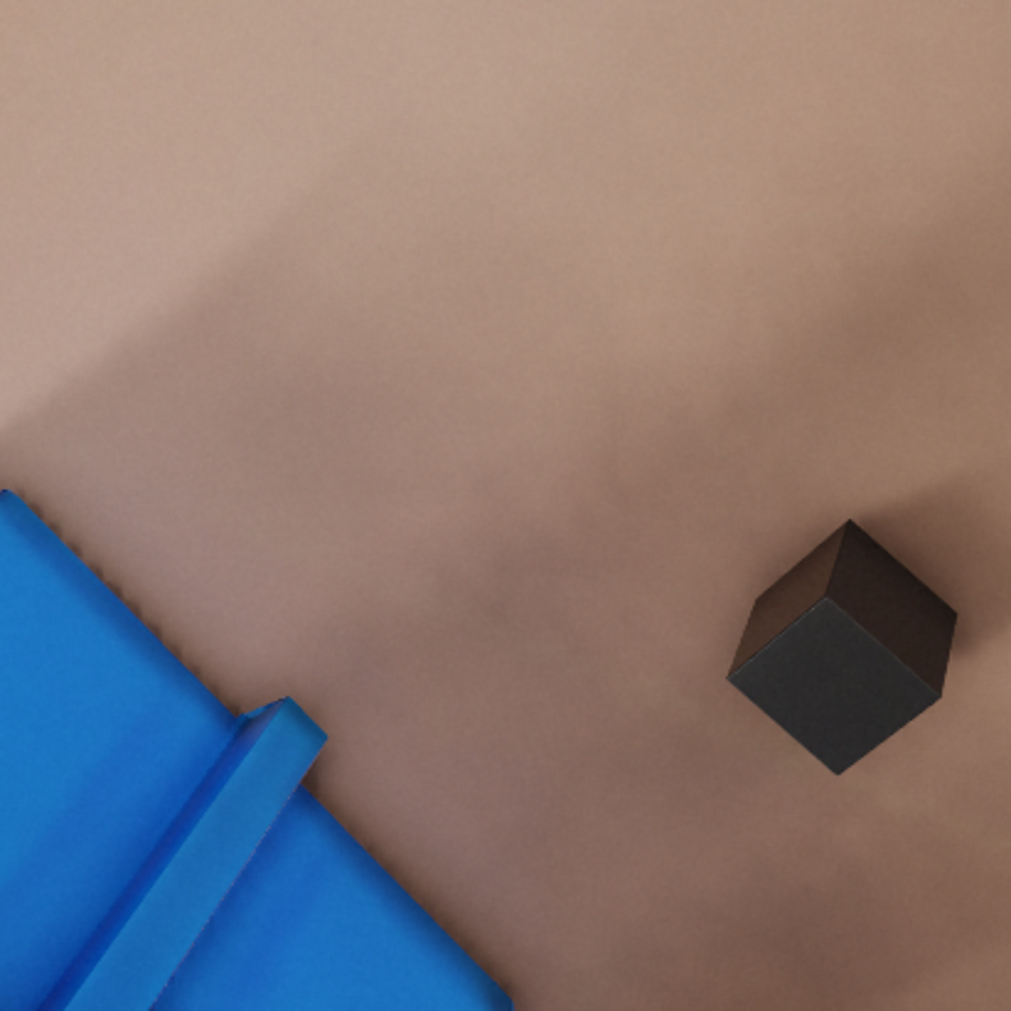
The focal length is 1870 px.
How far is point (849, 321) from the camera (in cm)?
43.0
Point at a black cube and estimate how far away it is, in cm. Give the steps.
Location: (842, 653)
Edges: (779, 726), (912, 575)
Size in pixels = sqrt((912 - 779)**2 + (726 - 575)**2) = 201 px
Physical size ~ 4.8 cm
Depth = focal length * physical size / size in pixels = 1870 * 4.8 / 201 = 44.7 cm
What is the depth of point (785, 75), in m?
0.411
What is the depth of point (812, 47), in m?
0.407
